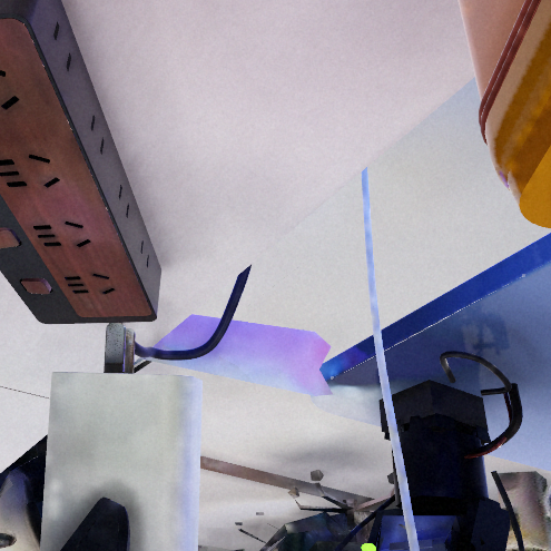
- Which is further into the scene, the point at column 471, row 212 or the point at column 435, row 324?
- The more distant is the point at column 471, row 212.
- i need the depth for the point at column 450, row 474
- About 46.4cm.
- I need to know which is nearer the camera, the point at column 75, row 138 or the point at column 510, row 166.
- That's the point at column 510, row 166.
